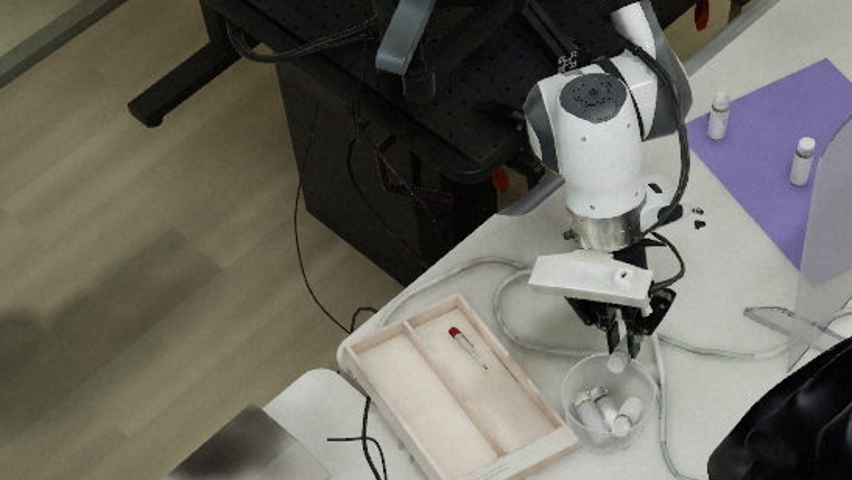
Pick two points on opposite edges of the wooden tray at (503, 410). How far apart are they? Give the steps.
True size ~ 18.8 cm
Edges: (401, 440), (513, 358)
Size in pixels = sqrt((513 - 401)**2 + (440 - 358)**2) = 139 px
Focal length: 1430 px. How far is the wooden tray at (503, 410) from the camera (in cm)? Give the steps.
Depth = focal length * true size / size in pixels = 1430 * 18.8 / 139 = 193.4 cm
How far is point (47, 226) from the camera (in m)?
3.037
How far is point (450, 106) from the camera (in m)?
2.081
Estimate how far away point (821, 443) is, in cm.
131.4
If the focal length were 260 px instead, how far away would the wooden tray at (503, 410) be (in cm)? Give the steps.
Depth = focal length * true size / size in pixels = 260 * 18.8 / 139 = 35.2 cm
